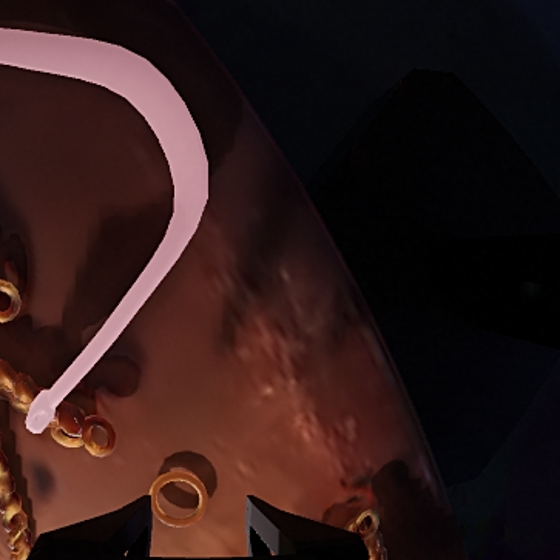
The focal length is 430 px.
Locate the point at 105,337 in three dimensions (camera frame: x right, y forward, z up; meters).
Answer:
(-0.067, 0.155, -0.021)

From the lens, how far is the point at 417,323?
70.2cm

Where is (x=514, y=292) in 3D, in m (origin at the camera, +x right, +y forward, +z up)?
(0.310, 0.517, -0.007)

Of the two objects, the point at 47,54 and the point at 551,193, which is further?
the point at 551,193

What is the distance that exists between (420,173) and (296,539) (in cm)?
69.0

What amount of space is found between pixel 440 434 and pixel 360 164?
487mm

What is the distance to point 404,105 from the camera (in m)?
0.69

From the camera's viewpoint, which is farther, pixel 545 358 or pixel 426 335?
pixel 545 358

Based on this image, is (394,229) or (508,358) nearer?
(394,229)

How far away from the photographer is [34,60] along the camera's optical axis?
15.3 centimetres

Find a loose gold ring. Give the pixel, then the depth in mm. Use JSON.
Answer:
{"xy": [156, 485], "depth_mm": 175}

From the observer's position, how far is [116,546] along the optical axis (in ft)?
0.30

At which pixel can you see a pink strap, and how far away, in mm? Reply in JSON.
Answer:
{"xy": [59, 54], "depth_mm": 155}

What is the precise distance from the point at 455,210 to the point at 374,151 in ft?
0.58

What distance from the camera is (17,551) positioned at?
0.16m

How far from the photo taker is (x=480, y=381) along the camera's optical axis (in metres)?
0.74

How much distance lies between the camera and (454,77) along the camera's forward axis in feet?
2.33

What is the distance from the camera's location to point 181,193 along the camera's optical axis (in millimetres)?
174

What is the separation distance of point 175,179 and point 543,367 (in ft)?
2.84
